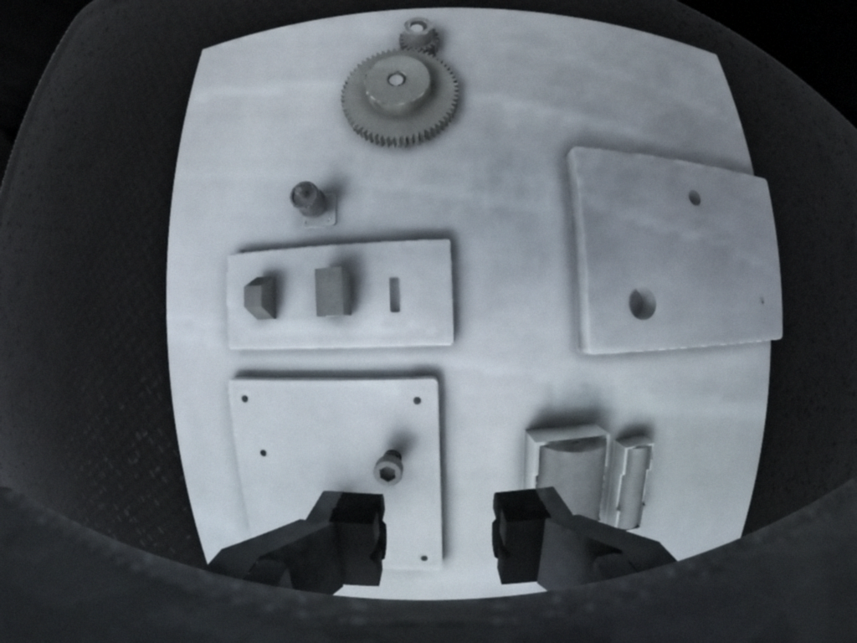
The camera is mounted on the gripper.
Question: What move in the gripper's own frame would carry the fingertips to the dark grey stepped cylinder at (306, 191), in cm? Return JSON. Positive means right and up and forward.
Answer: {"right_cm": -5.9, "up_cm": 10.6, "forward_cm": 7.4}

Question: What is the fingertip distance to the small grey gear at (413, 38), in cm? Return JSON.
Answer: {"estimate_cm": 21.7}

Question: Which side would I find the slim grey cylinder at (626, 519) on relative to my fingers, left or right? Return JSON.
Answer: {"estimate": "right"}

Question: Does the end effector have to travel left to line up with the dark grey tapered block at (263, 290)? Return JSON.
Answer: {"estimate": true}

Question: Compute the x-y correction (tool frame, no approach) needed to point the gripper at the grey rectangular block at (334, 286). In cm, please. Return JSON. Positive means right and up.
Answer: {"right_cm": -4.4, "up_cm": 6.2}

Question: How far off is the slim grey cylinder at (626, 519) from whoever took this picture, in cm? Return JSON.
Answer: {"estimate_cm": 16.7}

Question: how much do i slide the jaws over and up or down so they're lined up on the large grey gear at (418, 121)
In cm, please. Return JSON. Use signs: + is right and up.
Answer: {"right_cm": -0.9, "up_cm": 14.7}

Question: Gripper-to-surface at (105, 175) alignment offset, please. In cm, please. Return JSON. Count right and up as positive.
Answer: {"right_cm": -24.6, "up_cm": 15.5}

